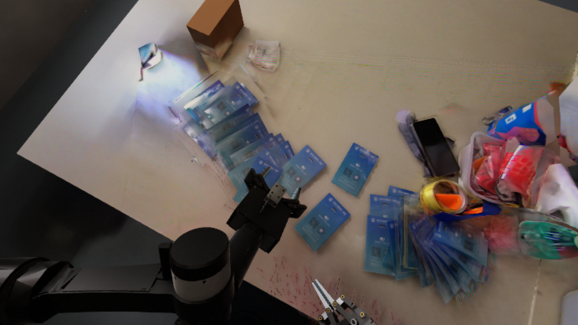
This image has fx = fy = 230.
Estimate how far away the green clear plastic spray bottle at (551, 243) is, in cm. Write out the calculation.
Real size ≈ 8.1 cm
Edge pixels: (551, 259), (553, 223)
Size in the image = √((553 - 551)² + (259 - 223)²) = 36 px
Depth = focal length · real size / size in the image = 230 · 8.1 / 36 = 51.8 cm
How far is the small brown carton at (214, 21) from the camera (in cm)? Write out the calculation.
Real size ≈ 13.3 cm
Edge pixels: (198, 9), (235, 36)
Size in the image = √((235 - 198)² + (36 - 9)²) = 46 px
Depth = focal length · real size / size in the image = 230 · 13.3 / 46 = 66.5 cm
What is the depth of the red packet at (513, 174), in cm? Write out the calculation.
Real size ≈ 14.5 cm
Edge pixels: (503, 202), (524, 144)
Size in the image = √((524 - 503)² + (202 - 144)²) = 62 px
Depth = focal length · real size / size in the image = 230 · 14.5 / 62 = 53.8 cm
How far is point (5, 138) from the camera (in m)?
1.494
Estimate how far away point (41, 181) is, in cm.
141.5
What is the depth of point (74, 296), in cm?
23.5
